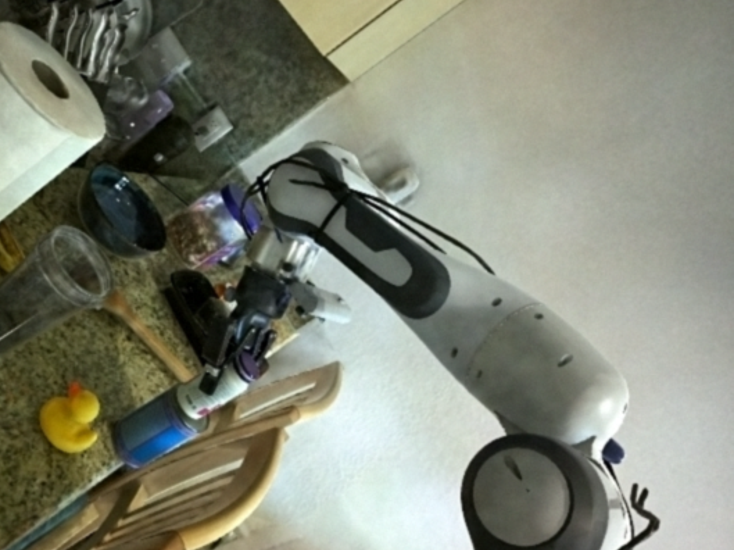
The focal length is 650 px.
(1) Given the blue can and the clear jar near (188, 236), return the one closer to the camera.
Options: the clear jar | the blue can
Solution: the blue can
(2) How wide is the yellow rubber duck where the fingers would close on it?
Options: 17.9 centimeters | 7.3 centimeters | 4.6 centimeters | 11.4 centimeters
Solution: 7.3 centimeters
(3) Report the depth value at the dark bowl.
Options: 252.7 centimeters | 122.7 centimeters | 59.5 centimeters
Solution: 122.7 centimeters
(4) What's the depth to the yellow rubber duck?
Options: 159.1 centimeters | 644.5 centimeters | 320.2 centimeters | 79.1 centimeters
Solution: 79.1 centimeters
